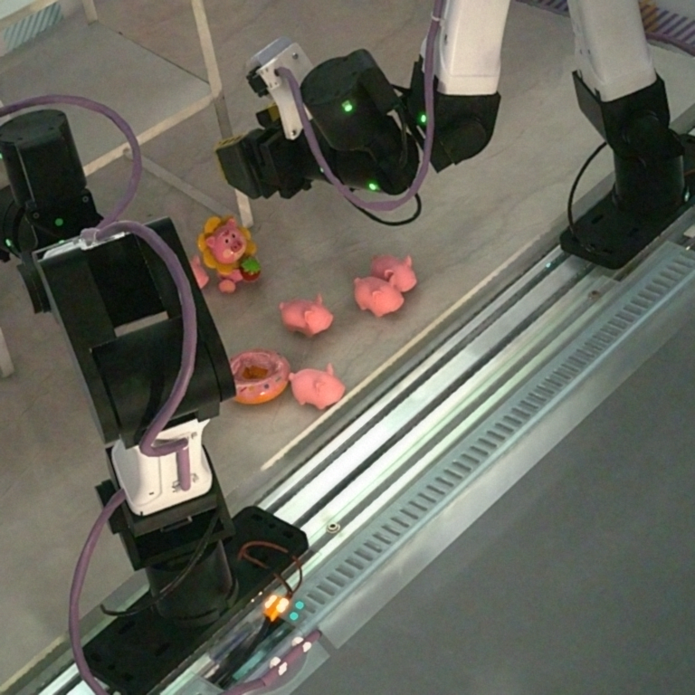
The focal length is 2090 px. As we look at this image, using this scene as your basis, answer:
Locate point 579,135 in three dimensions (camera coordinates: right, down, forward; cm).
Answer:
(23.0, -21.0, 207.4)

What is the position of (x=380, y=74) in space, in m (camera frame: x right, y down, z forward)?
(0.028, -0.229, 1.759)

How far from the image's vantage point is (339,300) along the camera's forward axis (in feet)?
6.32

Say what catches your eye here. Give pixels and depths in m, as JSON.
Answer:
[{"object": "pink plastic toy", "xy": [305, 318], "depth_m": 1.873}]

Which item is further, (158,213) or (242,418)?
(158,213)

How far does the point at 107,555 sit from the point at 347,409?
257 mm

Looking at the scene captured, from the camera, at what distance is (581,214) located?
2008 millimetres

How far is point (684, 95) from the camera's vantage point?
2.10 metres

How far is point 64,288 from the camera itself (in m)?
1.32

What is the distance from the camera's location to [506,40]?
222.4cm

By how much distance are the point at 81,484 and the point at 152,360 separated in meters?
0.50

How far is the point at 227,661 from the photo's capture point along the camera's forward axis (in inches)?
63.83

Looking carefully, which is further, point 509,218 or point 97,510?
point 509,218

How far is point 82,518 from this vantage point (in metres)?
1.75

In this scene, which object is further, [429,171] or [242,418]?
[429,171]

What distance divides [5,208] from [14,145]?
9.6 cm

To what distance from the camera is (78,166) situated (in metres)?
1.59

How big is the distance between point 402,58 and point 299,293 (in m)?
0.40
